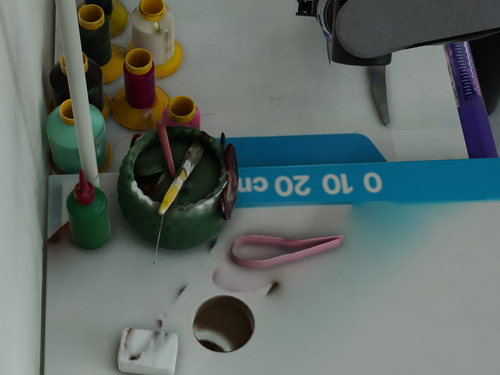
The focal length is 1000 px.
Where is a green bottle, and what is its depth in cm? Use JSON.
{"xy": [87, 234], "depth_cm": 103.7}
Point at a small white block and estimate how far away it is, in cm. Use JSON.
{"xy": [134, 356], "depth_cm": 98.4}
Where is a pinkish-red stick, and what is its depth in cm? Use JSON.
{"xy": [169, 160], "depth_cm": 104.3}
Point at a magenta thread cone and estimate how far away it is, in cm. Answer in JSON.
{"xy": [143, 102], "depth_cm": 116.1}
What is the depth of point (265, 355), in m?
1.015
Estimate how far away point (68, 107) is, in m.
1.097
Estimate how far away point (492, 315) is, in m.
1.044
